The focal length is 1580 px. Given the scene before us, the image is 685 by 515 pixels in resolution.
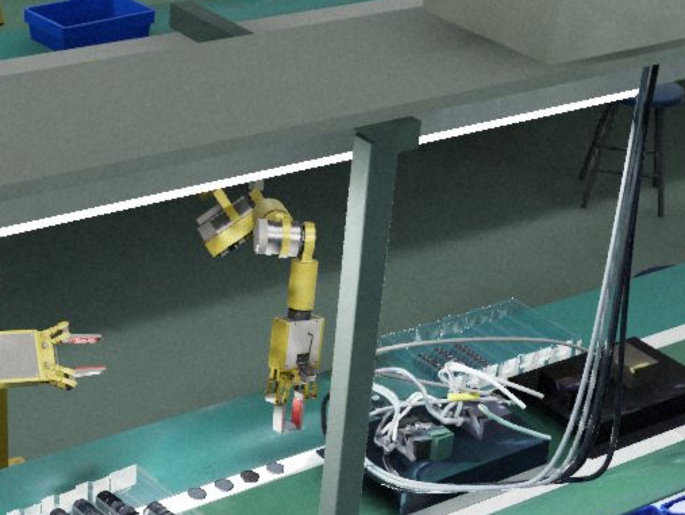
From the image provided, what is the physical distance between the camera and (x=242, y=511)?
282.0 centimetres

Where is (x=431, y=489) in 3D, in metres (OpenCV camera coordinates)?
(0.153, 0.400, 2.736)

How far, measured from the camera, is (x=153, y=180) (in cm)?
199.1

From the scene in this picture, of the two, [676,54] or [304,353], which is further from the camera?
[304,353]

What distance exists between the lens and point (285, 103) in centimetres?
205.2

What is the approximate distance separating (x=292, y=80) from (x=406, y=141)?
0.179 meters

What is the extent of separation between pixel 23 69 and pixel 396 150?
0.577 m

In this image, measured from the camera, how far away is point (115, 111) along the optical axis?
6.502 feet

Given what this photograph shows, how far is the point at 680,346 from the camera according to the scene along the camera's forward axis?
3.517 metres

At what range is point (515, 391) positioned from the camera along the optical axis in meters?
3.205

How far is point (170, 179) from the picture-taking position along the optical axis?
6.585ft

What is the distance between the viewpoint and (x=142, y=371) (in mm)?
4676

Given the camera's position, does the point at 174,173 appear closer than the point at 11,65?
Yes

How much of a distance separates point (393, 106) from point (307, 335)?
883 mm

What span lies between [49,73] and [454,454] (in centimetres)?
120.9

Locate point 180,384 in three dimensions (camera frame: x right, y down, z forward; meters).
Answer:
(-0.476, 0.374, 4.626)

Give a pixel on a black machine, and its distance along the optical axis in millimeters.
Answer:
(420, 467), 2897 millimeters
